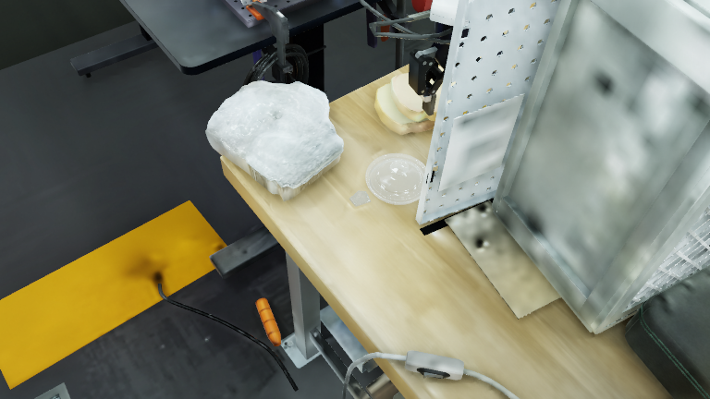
How much distance separates the camera from the white inline switch cable near <395, 356>?
Options: 67.7 centimetres | 107.3 centimetres
67.7 centimetres
Can you tell me which is farther away, the spot at <478, 184> or the spot at <557, 26>?
Options: the spot at <478, 184> | the spot at <557, 26>
the spot at <478, 184>
If I drew a straight line from the white inline switch cable near <395, 356> to the clear lid near <385, 180>, how long would it be?
Options: 48.6 centimetres | 25.7 centimetres
25.7 centimetres
Range to the clear lid near <385, 180>?
Options: 83.0 centimetres | 35.8 centimetres | 23.6 centimetres | 54.6 centimetres
83.0 centimetres
